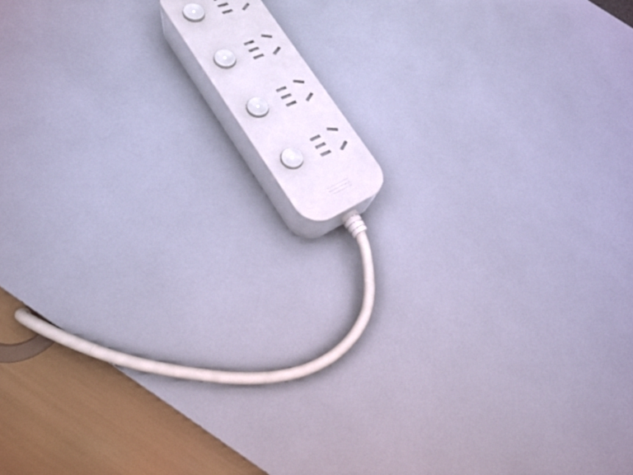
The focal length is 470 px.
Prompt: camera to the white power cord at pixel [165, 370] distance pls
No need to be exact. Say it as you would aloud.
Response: twenty-seven centimetres

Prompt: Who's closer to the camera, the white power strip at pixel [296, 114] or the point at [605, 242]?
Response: the white power strip at pixel [296, 114]

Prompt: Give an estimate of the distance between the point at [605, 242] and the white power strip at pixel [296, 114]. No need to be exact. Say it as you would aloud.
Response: twenty-six centimetres

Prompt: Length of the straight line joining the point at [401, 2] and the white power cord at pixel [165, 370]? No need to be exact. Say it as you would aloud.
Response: thirty-five centimetres

